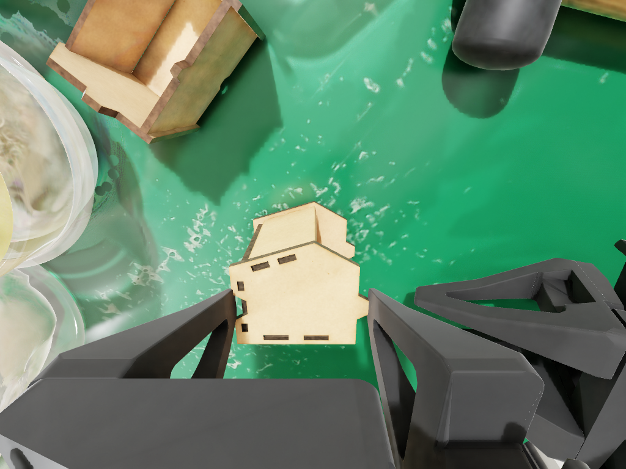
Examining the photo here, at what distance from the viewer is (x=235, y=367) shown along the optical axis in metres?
0.237

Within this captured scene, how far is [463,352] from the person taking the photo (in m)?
0.071

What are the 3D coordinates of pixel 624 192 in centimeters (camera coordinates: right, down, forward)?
(18.0, -2.4, 18.5)

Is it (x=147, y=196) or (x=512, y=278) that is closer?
(x=512, y=278)

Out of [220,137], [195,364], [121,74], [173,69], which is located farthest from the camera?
[195,364]

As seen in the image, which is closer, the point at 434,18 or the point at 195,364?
the point at 434,18

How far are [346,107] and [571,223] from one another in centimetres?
15.2

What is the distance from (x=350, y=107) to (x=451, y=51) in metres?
0.055

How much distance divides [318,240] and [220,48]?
11.0 cm

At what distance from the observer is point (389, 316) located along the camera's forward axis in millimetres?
108

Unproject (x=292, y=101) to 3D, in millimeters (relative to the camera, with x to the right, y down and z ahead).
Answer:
(-11, -69, 167)

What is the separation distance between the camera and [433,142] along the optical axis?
17.5 cm

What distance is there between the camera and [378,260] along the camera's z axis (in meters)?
0.203

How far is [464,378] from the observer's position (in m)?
0.065

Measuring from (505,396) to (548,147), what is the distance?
0.530ft

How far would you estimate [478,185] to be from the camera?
0.603 ft

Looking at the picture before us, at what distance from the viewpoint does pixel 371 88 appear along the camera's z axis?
0.540ft
